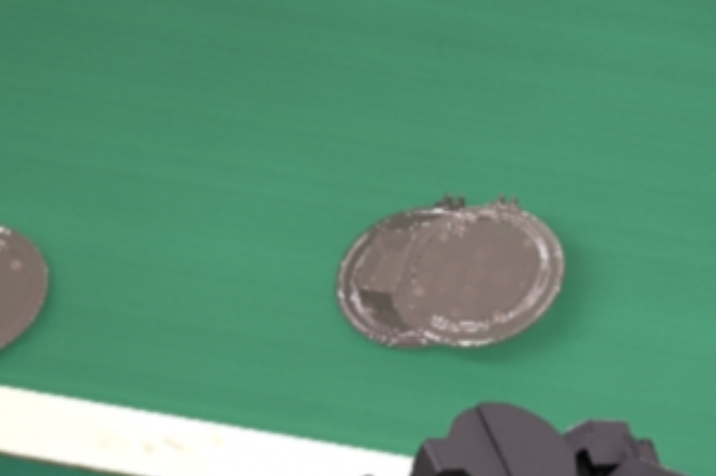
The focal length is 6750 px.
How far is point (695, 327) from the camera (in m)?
3.472
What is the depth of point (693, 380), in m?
3.453
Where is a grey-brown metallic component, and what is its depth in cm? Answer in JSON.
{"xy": [446, 273], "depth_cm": 348.5}
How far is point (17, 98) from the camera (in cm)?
364.2
